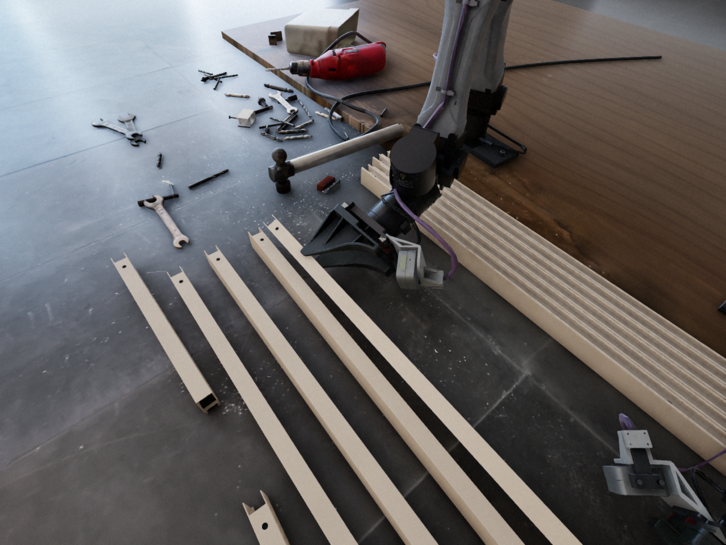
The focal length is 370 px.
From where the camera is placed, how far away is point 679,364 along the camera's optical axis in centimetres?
46.1

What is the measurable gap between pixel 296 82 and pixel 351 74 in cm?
14.6

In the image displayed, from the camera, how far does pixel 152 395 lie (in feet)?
1.500

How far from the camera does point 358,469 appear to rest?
1.240 ft

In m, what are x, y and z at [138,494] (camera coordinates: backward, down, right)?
(-0.391, 0.233, -0.236)

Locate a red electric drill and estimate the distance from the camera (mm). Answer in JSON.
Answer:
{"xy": [375, 59], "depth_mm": 953}

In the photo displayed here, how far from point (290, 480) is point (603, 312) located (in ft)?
1.491

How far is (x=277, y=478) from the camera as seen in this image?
404 mm

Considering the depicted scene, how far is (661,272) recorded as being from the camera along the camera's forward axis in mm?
576

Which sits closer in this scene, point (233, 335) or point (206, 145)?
point (233, 335)

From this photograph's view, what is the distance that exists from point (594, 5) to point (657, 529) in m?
1.886

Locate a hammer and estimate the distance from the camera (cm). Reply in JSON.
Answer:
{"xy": [281, 180], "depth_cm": 68.3}

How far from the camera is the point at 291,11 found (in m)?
1.374

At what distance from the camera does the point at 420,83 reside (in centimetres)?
95.5

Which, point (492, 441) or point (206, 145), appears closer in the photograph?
point (492, 441)

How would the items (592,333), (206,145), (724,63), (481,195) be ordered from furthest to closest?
1. (724,63)
2. (206,145)
3. (481,195)
4. (592,333)

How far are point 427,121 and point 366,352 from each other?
0.330 metres

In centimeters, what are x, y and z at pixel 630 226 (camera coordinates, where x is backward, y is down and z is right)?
(-64.2, -8.0, 46.3)

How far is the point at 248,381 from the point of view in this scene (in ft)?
1.418
